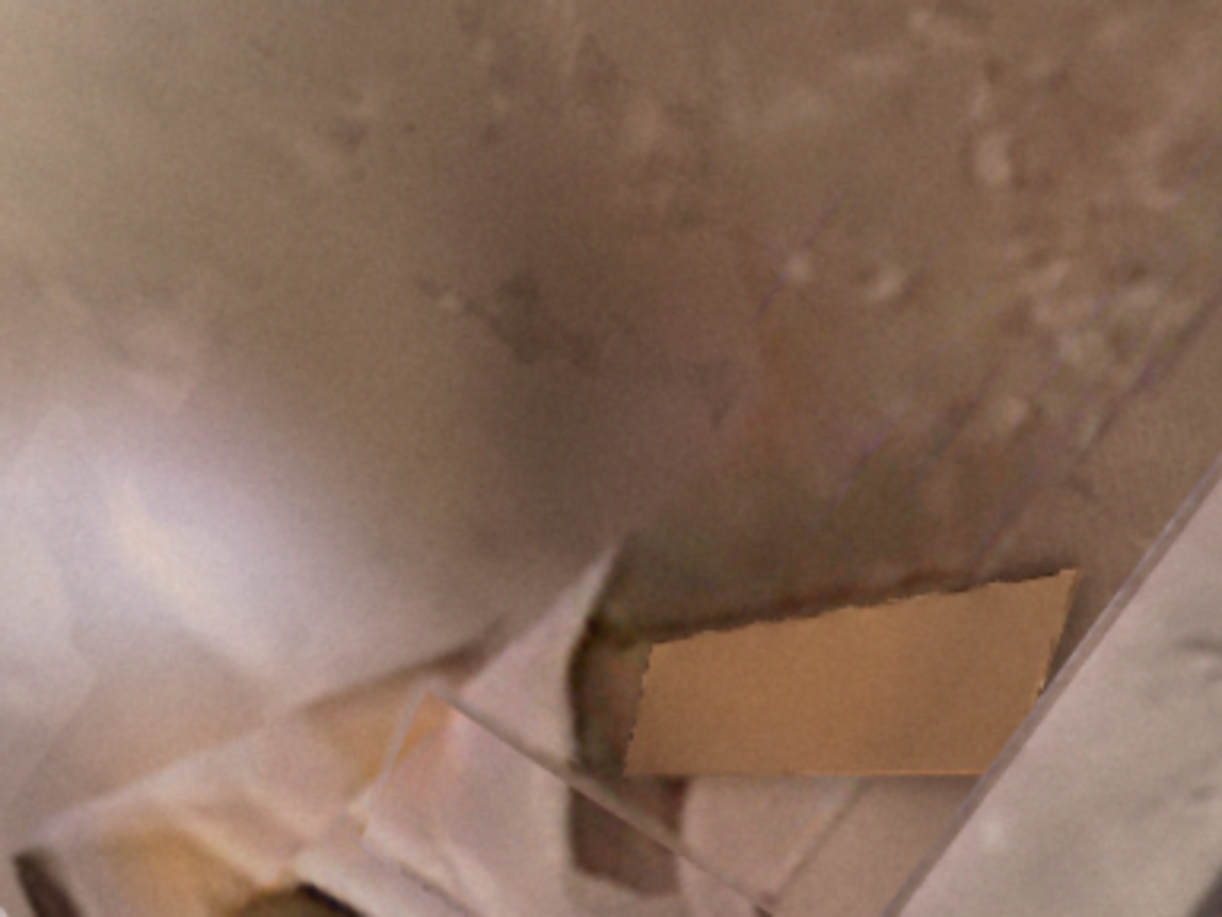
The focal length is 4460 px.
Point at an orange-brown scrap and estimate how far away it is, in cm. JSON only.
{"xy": [927, 667], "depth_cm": 121.3}
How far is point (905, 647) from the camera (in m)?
1.215
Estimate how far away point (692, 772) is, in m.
1.242
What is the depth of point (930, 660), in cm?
121.2
